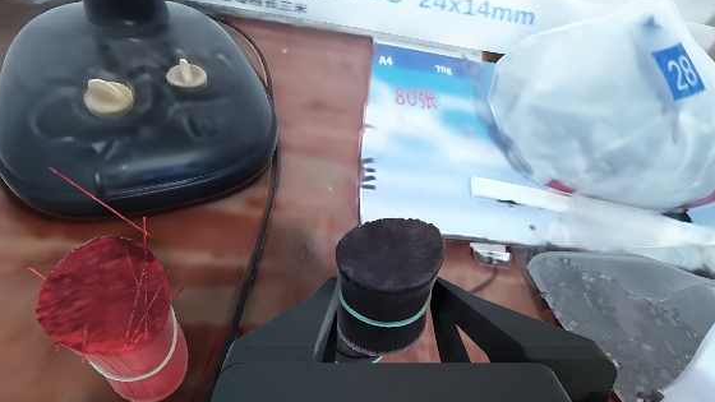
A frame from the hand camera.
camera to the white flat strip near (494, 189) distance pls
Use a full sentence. Judging by eye, the white flat strip near (494, 189) is 35.9 cm from the camera.
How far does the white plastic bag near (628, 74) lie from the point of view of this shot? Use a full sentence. Relative to the camera, the white plastic bag near (628, 74) sits at a depth of 36.2 cm.
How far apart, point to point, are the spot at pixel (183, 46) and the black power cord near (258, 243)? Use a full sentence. Taking depth into account, the spot at pixel (183, 46) and the black power cord near (258, 243) are 18.5 cm apart.
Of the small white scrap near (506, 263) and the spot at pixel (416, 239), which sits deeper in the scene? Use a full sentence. Between the small white scrap near (506, 263) and the spot at pixel (416, 239), the one lying at greater depth is the small white scrap near (506, 263).
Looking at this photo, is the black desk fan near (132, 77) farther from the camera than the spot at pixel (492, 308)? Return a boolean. true
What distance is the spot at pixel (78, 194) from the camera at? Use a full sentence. The depth at the spot at pixel (78, 194) is 25.8 cm.
